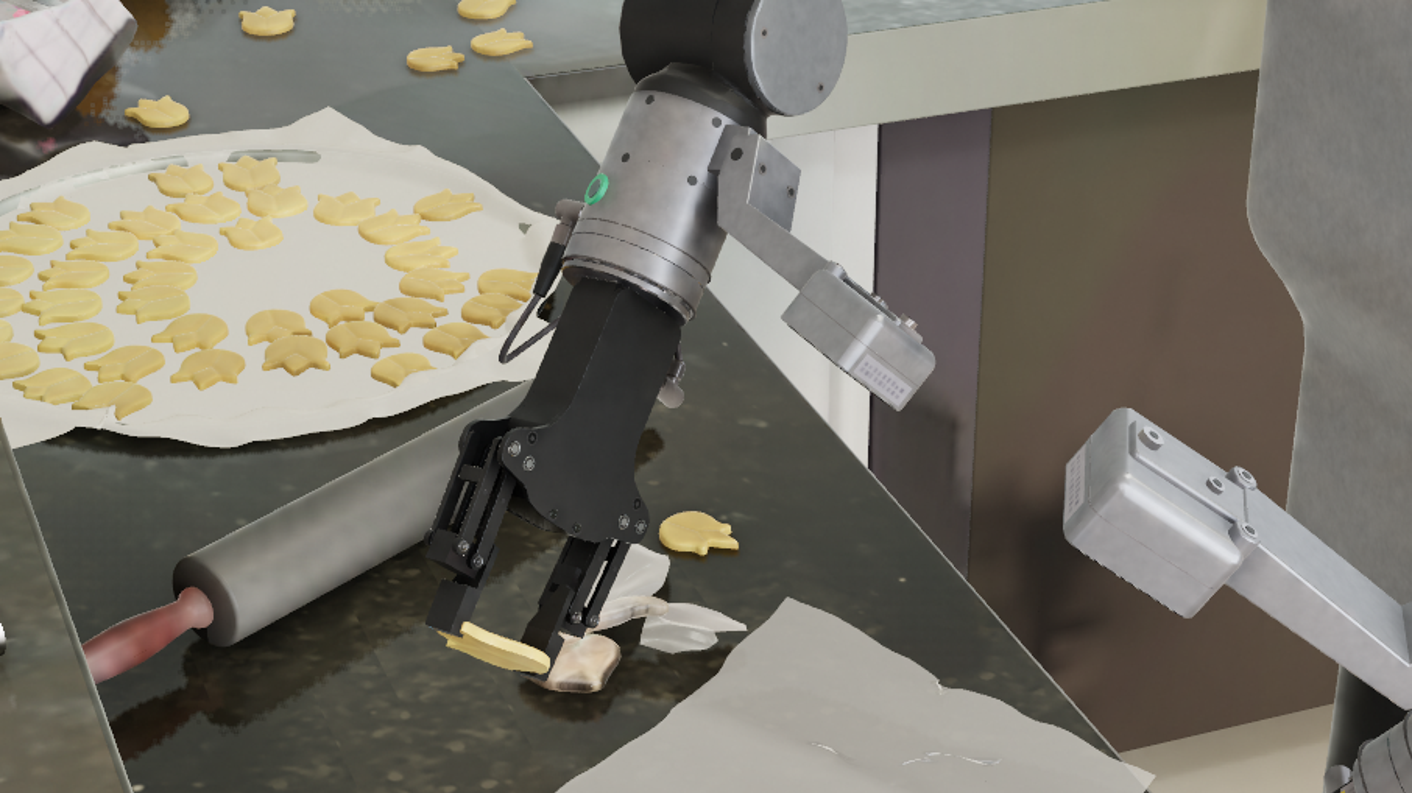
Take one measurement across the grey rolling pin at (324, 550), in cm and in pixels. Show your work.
Real size ~ 4.9 cm
Edges: (297, 500), (342, 583)
Size in pixels = sqrt((342 - 297)**2 + (583 - 500)**2) = 94 px
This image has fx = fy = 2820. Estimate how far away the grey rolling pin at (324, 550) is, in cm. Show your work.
Depth = focal length * real size / size in pixels = 2820 * 4.9 / 94 = 147.0 cm
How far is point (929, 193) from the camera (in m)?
2.33
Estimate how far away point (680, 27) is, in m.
1.12
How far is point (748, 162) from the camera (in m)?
1.09
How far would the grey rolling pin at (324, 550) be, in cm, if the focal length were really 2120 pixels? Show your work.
Depth = focal length * real size / size in pixels = 2120 * 4.9 / 94 = 110.5 cm
